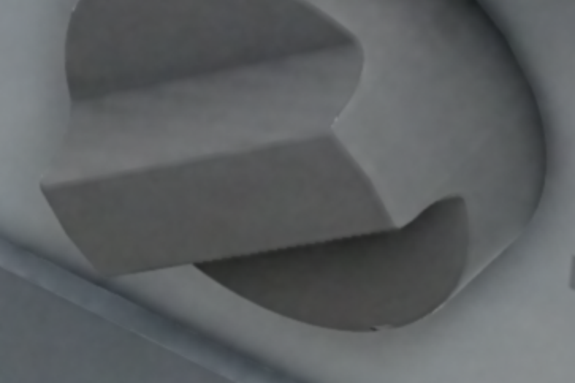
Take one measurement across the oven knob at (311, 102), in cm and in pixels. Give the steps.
Actual size ~ 4.7 cm
Opposite edges: (65, 46), (546, 156)
Size in the image = sqrt((546 - 65)**2 + (156 - 46)**2) = 493 px
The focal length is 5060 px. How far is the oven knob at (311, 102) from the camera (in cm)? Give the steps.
Distance = focal length * actual size / size in the image = 5060 * 4.7 / 493 = 48.2 cm
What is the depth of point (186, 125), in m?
0.461
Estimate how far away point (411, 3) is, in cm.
45.1
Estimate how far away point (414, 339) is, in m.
0.491
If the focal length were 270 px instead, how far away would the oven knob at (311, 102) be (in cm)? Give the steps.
Distance = focal length * actual size / size in the image = 270 * 4.7 / 493 = 2.6 cm
